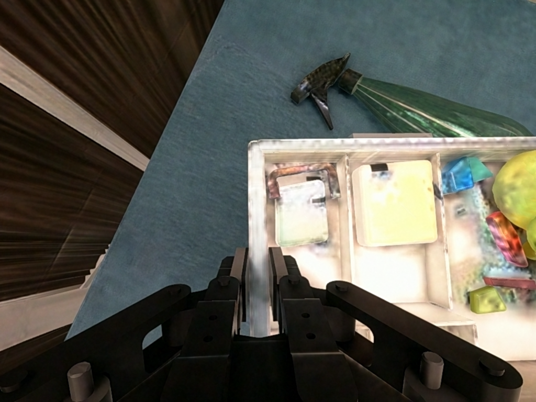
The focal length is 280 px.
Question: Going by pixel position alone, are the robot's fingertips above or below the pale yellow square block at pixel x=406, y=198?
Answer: below

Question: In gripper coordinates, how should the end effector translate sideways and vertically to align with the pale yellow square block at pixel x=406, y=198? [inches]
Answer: right by 3.6 and up by 1.3

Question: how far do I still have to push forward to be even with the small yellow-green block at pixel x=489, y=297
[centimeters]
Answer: 2.0

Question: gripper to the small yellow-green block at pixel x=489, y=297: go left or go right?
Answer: right

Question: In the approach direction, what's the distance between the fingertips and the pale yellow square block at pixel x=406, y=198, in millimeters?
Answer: 28

